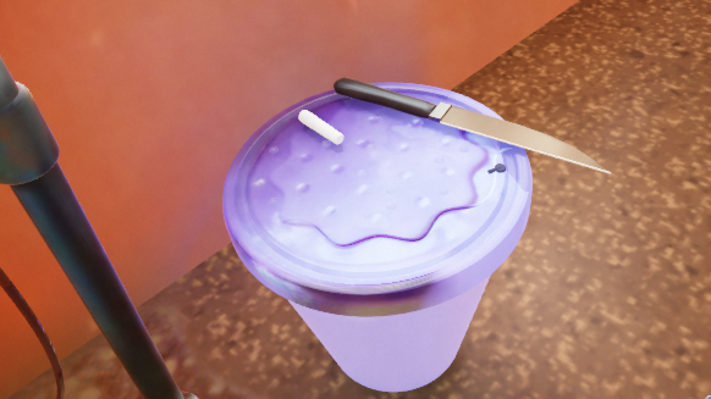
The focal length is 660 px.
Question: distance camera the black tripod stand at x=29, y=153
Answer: 21.5 cm

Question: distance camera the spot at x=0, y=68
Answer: 20.2 cm

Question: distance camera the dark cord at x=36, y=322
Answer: 25.7 cm

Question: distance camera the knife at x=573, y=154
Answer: 46.8 cm

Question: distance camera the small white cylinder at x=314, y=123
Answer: 52.2 cm

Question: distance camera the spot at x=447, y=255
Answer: 42.7 cm

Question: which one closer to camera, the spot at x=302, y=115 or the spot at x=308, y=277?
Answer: The spot at x=308, y=277

